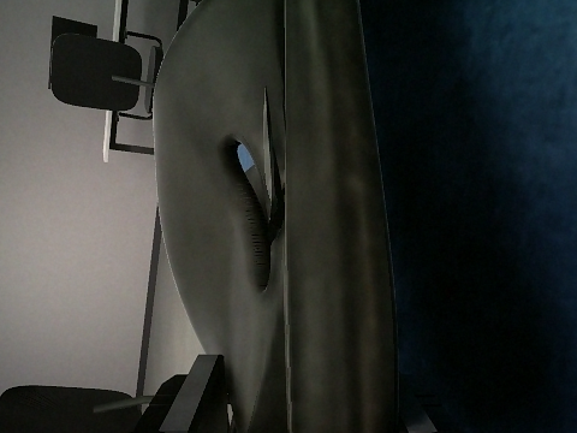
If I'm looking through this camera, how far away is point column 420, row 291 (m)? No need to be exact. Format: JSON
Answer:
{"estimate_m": 0.16}
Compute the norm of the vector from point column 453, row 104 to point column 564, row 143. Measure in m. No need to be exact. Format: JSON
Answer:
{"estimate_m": 0.05}
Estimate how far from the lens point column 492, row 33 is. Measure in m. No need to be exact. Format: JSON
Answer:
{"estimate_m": 0.14}
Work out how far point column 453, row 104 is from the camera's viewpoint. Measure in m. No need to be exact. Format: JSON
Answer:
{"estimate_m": 0.16}
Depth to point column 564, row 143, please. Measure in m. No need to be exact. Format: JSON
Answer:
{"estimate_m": 0.12}
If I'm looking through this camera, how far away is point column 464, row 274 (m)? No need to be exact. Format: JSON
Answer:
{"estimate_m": 0.15}
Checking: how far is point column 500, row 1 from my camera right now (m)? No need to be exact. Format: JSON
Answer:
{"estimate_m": 0.14}
